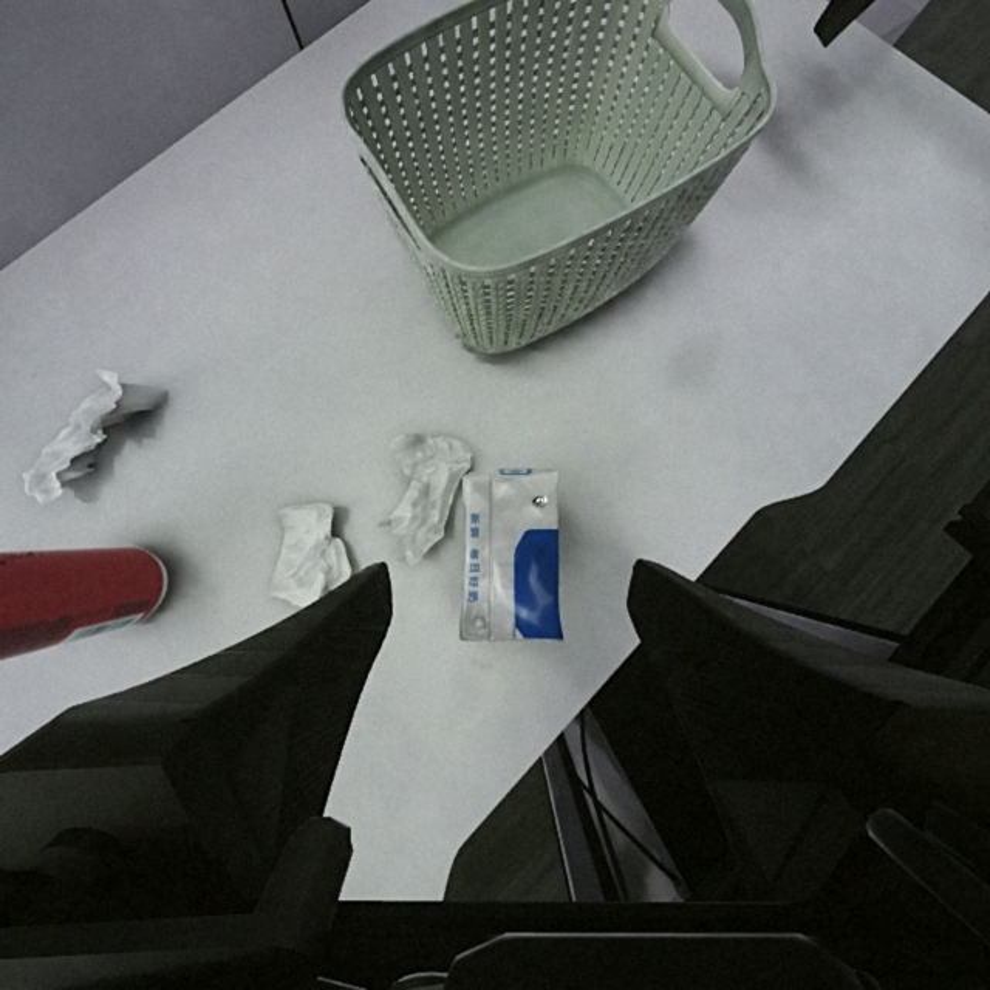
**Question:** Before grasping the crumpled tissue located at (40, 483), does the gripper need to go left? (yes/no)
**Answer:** Yes.

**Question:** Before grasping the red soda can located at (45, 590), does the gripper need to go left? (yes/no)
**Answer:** Yes.

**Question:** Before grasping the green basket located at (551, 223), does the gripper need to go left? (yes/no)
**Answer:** No.

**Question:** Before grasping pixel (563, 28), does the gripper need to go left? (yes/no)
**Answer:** No.

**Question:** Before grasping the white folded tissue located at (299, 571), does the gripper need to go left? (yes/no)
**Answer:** Yes.

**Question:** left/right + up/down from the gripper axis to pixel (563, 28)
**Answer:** Right 1.5 inches and up 11.4 inches.

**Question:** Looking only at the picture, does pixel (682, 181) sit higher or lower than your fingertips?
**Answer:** Higher.

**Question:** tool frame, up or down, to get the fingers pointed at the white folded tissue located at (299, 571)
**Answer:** Down.

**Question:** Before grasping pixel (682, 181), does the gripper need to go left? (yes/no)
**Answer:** No.

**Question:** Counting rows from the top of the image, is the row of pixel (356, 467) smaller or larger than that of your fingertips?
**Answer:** Smaller.

